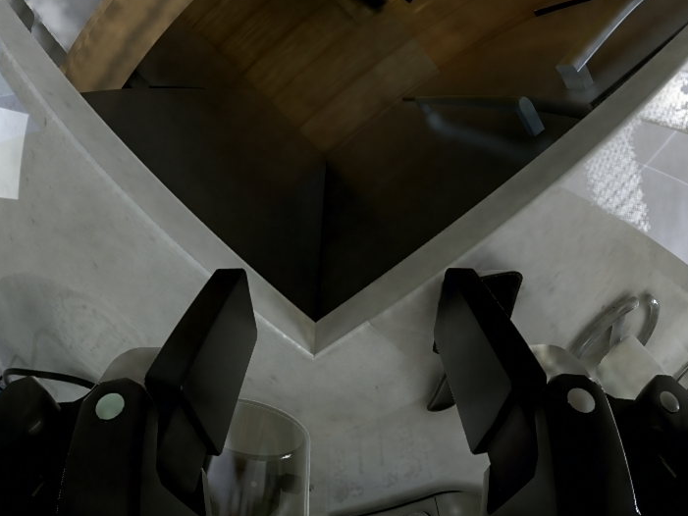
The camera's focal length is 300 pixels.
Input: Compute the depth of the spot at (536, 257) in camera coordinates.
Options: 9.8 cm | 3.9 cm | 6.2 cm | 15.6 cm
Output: 15.6 cm
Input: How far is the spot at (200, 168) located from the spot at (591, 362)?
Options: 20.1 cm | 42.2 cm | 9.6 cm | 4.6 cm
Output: 42.2 cm
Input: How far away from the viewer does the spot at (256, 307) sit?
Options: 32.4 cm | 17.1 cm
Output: 17.1 cm
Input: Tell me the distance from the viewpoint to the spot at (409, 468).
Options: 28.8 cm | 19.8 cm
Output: 28.8 cm
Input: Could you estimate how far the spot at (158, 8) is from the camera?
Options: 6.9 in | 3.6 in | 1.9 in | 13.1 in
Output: 6.9 in
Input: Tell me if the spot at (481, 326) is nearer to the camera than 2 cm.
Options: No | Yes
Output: No
